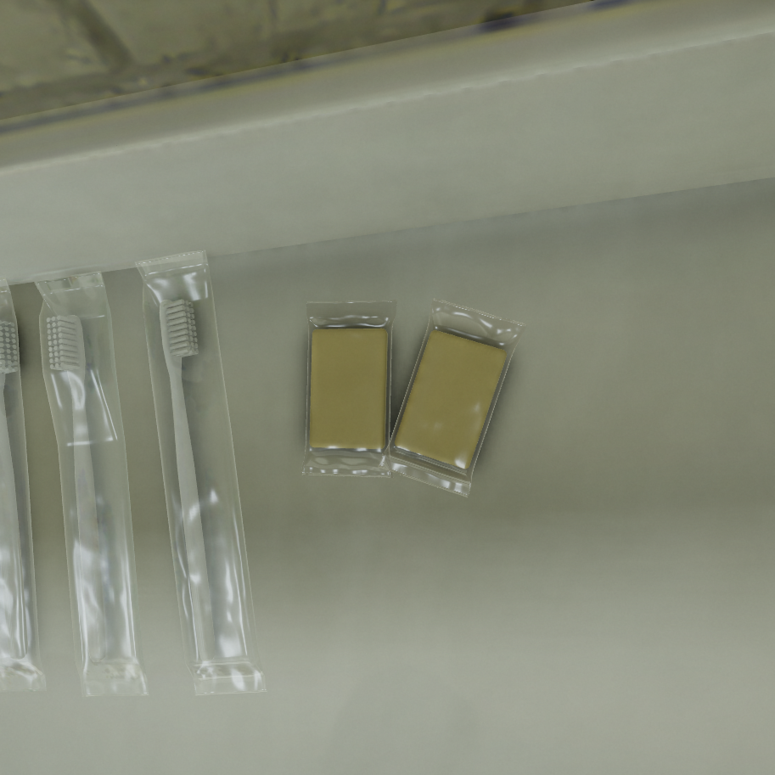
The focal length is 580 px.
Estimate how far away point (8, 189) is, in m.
0.197
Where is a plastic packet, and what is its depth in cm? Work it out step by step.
Position in the image: (435, 412)
Endpoints: (422, 482), (480, 310)
Size in the image = √((480 − 422)² + (482 − 310)²) = 182 px
Real size ≈ 7.8 cm
Distance = focal length × real size ÷ size in the image = 580 × 7.8 ÷ 182 = 24.9 cm
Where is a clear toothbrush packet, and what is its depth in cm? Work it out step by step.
Position in the image: (197, 557)
Endpoints: (168, 255), (228, 694)
Size in the image = √((228 − 168)² + (694 − 255)²) = 443 px
Real size ≈ 20.7 cm
Distance = focal length × real size ÷ size in the image = 580 × 20.7 ÷ 443 = 27.1 cm
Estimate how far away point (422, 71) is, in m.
0.162
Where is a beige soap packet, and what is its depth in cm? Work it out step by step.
Position in the image: (366, 333)
Endpoints: (347, 476), (351, 300)
Size in the image = √((351 − 347)² + (476 − 300)²) = 176 px
Real size ≈ 7.9 cm
Distance = focal length × real size ÷ size in the image = 580 × 7.9 ÷ 176 = 26.0 cm
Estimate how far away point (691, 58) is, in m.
0.153
